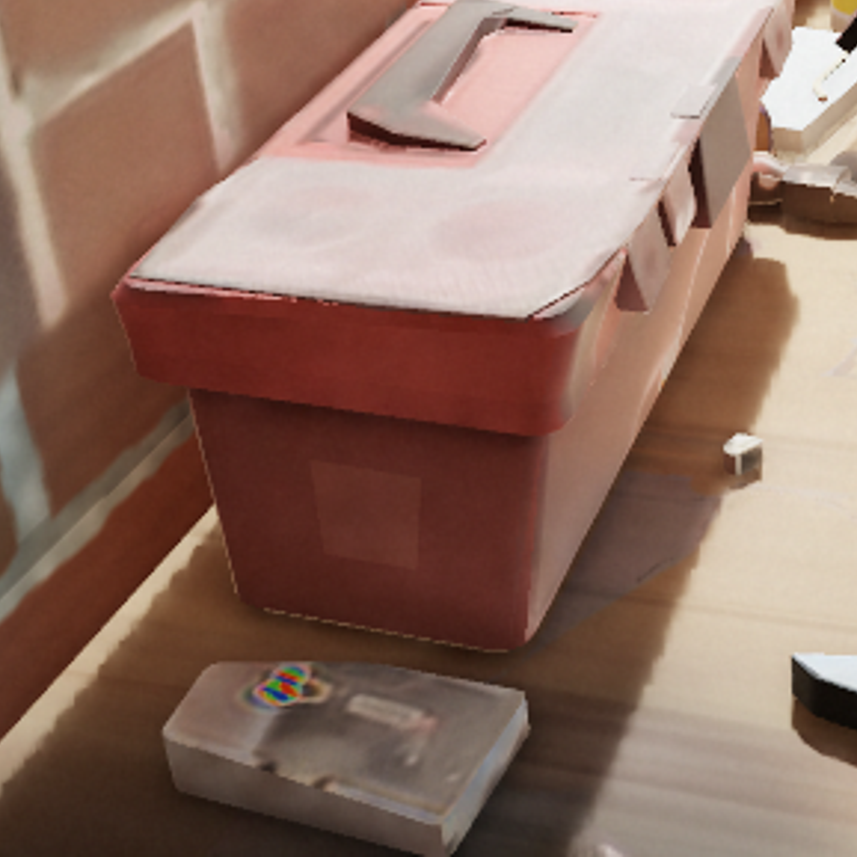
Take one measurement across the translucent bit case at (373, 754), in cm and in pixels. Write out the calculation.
Physical size ≈ 11.5 cm
Edge pixels: (172, 716), (500, 778)
Apparent size = √((500 − 172)² + (778 − 716)²) = 334 px
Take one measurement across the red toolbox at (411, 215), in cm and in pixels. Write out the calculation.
Physical size ≈ 20.6 cm
Edge pixels: (266, 140), (678, 352)
Apparent size = √((678 − 266)² + (352 − 140)²) = 463 px
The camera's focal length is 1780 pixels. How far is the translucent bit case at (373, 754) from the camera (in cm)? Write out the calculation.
Depth = focal length × physical size ÷ apparent size = 1780 × 11.5 ÷ 334 = 61.3 cm
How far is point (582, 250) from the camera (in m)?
0.63
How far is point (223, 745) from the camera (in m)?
0.60
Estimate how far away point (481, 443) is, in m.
0.64
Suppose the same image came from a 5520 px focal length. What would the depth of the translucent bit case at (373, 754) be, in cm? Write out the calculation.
Depth = focal length × physical size ÷ apparent size = 5520 × 11.5 ÷ 334 = 190.1 cm
